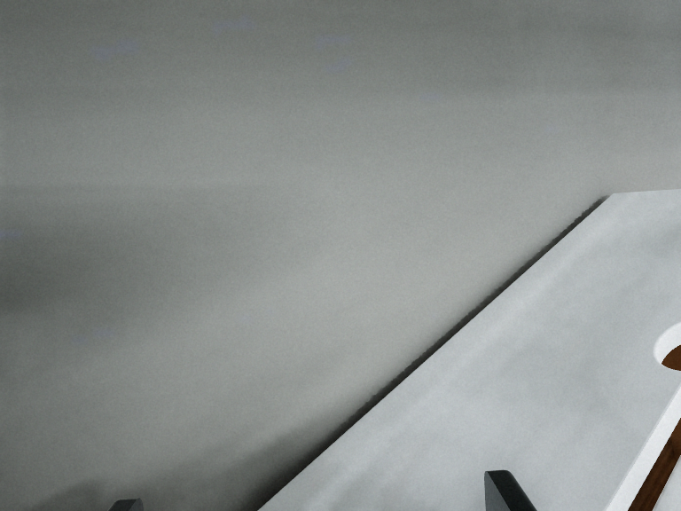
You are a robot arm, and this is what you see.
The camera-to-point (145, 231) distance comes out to 0.172 metres.
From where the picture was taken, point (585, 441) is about 0.173 metres away.
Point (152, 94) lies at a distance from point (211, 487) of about 0.127 metres.
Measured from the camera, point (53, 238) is 0.156 metres away.
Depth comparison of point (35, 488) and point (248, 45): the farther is point (248, 45).
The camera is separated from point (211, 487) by 0.188 metres.
